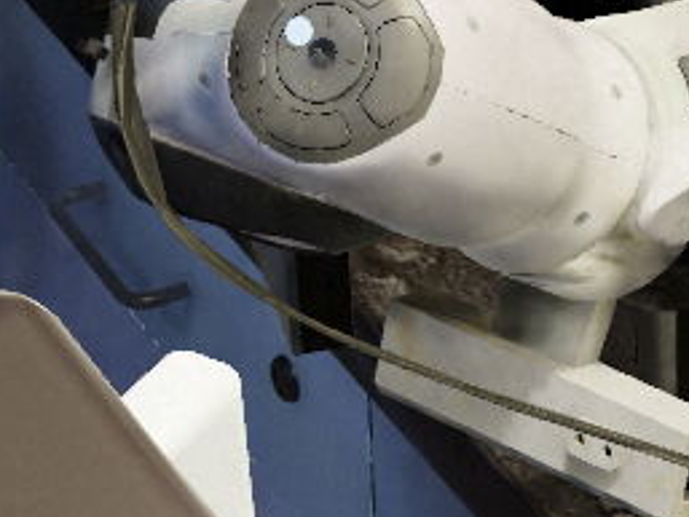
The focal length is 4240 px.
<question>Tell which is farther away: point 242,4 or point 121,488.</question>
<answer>point 242,4</answer>
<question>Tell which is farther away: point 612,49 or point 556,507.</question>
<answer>point 556,507</answer>
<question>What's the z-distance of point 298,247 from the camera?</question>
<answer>1.43 meters</answer>
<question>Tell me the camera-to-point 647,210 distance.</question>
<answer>1.40 meters</answer>
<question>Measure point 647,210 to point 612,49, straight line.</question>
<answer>0.05 meters</answer>
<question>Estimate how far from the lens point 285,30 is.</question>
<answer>1.32 meters</answer>
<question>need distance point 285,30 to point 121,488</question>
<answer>0.65 meters</answer>
